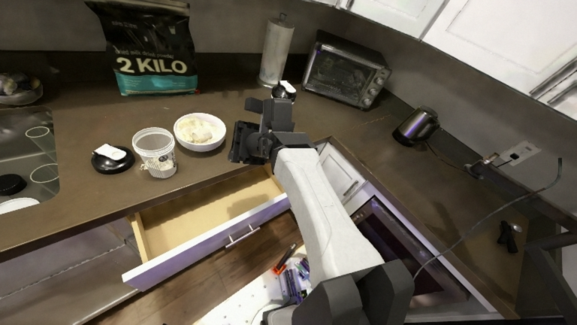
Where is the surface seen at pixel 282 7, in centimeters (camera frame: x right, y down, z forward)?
(-3.0, -81.4, 100.5)

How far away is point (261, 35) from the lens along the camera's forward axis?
1.04m

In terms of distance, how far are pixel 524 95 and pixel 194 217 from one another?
1256mm

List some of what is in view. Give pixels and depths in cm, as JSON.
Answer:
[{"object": "kettle", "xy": [420, 116], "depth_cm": 98.0}, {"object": "open clear cup", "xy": [156, 148], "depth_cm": 57.4}, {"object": "toaster oven", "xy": [330, 71], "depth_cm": 106.7}, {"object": "black lid", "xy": [14, 183], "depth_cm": 60.5}]

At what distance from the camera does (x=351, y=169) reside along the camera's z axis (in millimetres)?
933

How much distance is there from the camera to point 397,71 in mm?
1218

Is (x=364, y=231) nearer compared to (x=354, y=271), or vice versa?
(x=354, y=271)

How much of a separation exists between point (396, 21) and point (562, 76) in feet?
1.82

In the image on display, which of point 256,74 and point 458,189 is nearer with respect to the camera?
point 458,189

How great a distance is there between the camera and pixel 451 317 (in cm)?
79.7

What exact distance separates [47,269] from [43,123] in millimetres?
489

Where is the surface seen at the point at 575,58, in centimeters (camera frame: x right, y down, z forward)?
(82.5, -30.0, 54.9)

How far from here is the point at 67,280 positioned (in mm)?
597

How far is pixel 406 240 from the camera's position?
2.731ft

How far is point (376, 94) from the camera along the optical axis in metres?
1.12

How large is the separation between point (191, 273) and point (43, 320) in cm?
60.3

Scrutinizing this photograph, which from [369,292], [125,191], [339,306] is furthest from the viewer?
[125,191]

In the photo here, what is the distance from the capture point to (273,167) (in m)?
0.32
